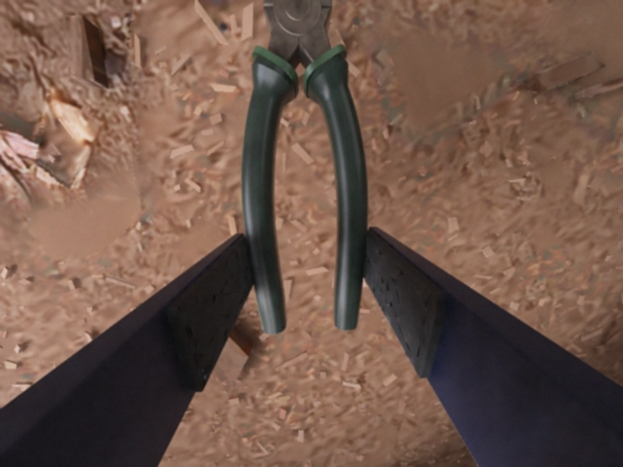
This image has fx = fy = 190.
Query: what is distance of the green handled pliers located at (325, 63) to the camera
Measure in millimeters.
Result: 68 millimeters
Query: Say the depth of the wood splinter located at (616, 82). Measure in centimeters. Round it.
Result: 14 centimeters
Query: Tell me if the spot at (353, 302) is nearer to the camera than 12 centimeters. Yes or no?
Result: Yes
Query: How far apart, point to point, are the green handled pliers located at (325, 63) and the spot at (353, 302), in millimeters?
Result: 95 millimeters
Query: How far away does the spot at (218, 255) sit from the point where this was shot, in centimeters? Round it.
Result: 6 centimeters
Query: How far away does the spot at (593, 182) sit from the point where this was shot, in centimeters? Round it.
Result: 16 centimeters
